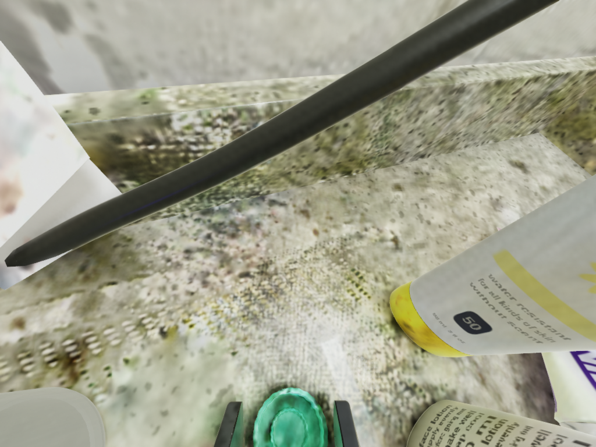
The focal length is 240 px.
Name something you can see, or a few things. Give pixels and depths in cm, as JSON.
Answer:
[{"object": "black power cord", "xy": [451, 35], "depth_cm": 4.2}]

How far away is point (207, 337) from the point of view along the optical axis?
13.6cm

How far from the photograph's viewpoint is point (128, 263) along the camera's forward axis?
0.151 m

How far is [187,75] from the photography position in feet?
0.392

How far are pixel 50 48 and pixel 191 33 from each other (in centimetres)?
5.4

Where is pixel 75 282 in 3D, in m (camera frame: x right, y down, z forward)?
(-0.133, 0.035, 0.142)

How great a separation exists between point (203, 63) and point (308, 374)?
17.3 cm

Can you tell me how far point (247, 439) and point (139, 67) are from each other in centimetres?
18.4

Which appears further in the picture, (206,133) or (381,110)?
(381,110)

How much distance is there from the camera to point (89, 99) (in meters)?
0.107

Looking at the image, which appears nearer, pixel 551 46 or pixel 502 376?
pixel 502 376

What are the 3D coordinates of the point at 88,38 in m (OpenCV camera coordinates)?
(-0.084, -0.075, 0.095)

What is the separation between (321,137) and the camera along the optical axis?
15.9 cm

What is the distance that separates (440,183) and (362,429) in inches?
7.98

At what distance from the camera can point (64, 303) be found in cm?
13.5

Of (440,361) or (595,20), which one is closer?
(440,361)

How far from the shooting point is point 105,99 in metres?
0.108

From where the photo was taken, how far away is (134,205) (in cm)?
6.0
